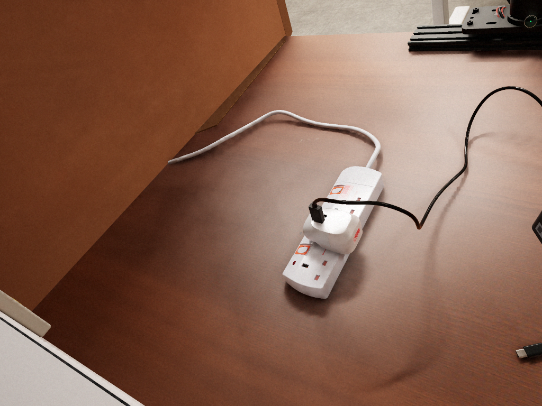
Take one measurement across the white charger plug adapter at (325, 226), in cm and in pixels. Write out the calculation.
Actual size ≈ 7.1 cm
Edge pixels: (305, 220), (360, 238)
Size in pixels = √((360 − 305)² + (238 − 220)²) = 58 px
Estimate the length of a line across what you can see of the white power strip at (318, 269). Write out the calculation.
Actual size ≈ 6.6 cm
Edge pixels: (292, 256), (336, 279)
Size in pixels = √((336 − 292)² + (279 − 256)²) = 50 px
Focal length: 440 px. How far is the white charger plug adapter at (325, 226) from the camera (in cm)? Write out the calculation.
Distance from the camera = focal length × actual size / size in pixels = 440 × 7.1 / 58 = 53.9 cm
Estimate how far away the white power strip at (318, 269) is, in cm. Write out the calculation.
Distance from the camera = focal length × actual size / size in pixels = 440 × 6.6 / 50 = 58.1 cm
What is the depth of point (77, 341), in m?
0.629
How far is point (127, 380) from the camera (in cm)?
55.8
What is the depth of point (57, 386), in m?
0.142
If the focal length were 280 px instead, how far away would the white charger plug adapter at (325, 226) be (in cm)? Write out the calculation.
Distance from the camera = focal length × actual size / size in pixels = 280 × 7.1 / 58 = 34.3 cm
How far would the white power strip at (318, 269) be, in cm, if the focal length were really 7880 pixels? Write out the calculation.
Distance from the camera = focal length × actual size / size in pixels = 7880 × 6.6 / 50 = 1040.2 cm
